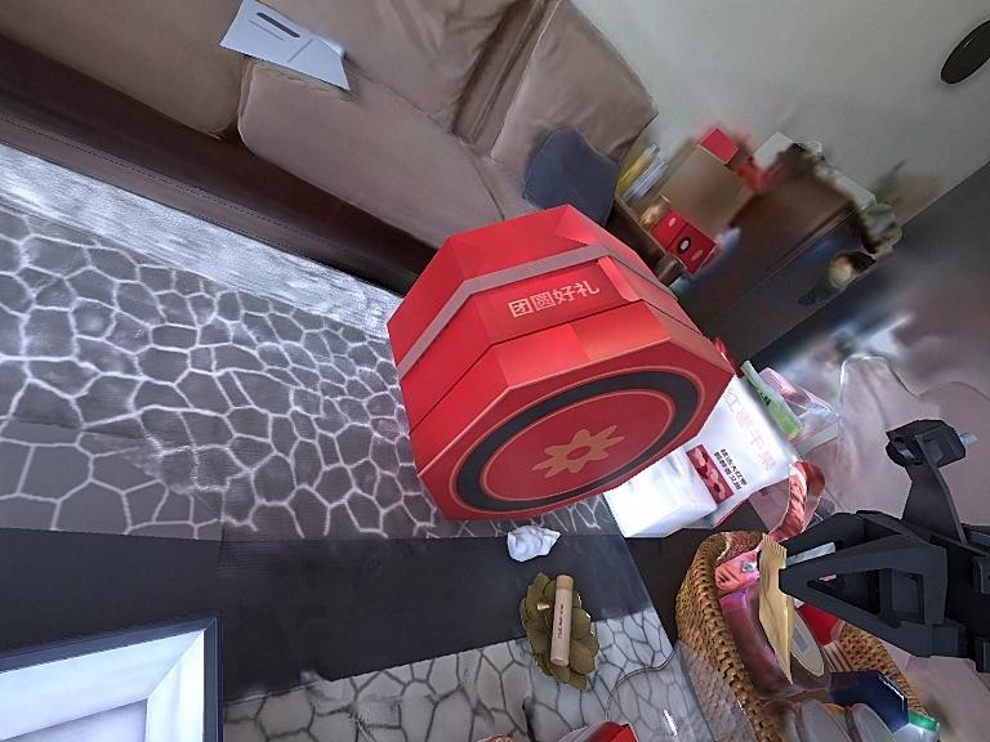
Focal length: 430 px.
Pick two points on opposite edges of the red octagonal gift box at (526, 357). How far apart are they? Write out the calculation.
True size ≈ 23.6 cm
Edges: (402, 398), (680, 307)
Size in the image = √((680 − 402)² + (398 − 307)²) = 293 px
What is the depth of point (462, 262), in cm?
33.4
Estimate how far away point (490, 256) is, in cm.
33.4
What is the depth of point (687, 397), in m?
0.35
